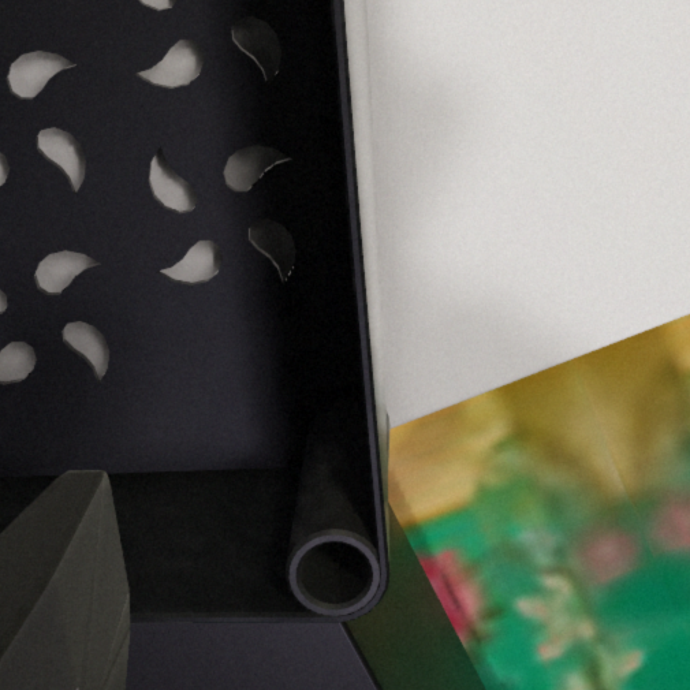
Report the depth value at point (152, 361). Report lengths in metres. Roughly 0.271 metres from the viewpoint.
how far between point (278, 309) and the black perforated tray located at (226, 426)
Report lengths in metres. Looks like 0.024 metres.
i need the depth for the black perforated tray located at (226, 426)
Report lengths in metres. Close to 0.275 metres.
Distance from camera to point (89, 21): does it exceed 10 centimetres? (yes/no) Yes
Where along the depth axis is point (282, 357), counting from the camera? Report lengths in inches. Somewhere near 10.6 inches.
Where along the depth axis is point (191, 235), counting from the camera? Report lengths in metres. Approximately 0.262 metres.
